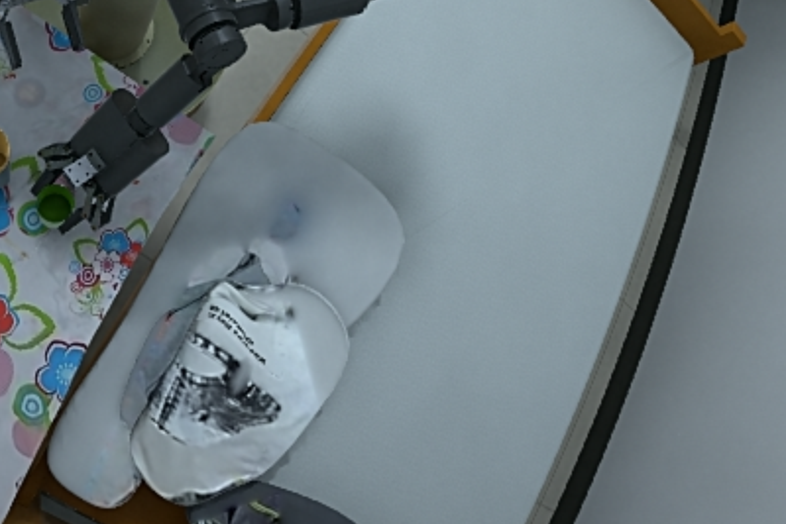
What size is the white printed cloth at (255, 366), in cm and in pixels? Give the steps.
True size: about 42.5 cm
Opposite edges: (180, 504), (301, 284)
Apparent size = sqrt((301 - 180)^2 + (504 - 284)^2) = 251 px
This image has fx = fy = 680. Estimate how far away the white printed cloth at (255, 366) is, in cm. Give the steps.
Distance = focal length * true size / apparent size = 680 * 42.5 / 251 = 115.1 cm
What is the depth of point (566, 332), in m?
1.534
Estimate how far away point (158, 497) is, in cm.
121.5
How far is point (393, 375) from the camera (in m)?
1.322
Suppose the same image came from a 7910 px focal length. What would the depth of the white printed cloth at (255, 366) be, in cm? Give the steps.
Distance = focal length * true size / apparent size = 7910 * 42.5 / 251 = 1339.3 cm
